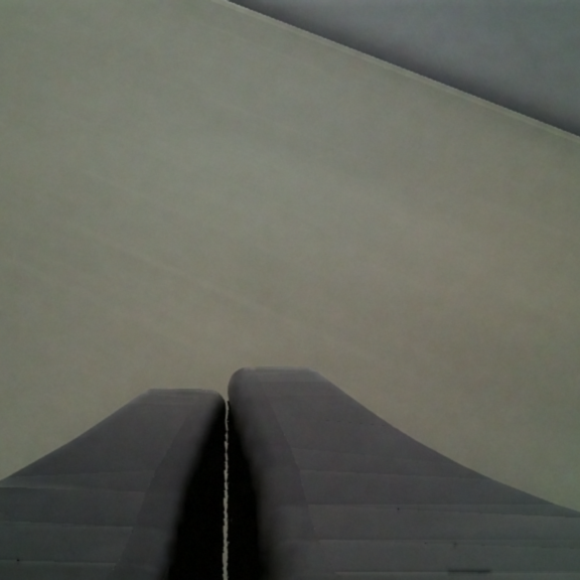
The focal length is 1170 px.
By how much, and which way, is the point at (391, 173) off to the side of the gripper? 2.9 cm to the right.
Tell me the along-axis distance from the gripper's tips to the point at (391, 173). About 14.3 cm.
Is the gripper going to be short of the point at (293, 275) even after moving 5 cm in the direction it points? Reply YES or NO. YES.
How far above or below the gripper's pointing line is the point at (391, 173) in the wrist camera image? 0.2 cm up.
